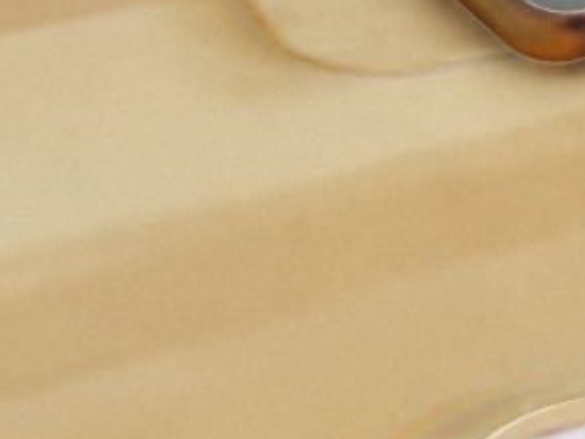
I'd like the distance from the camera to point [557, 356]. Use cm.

35 cm

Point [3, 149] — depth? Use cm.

37 cm

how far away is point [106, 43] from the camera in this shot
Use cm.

40 cm

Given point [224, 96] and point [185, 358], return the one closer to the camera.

Point [185, 358]

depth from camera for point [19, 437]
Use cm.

32 cm

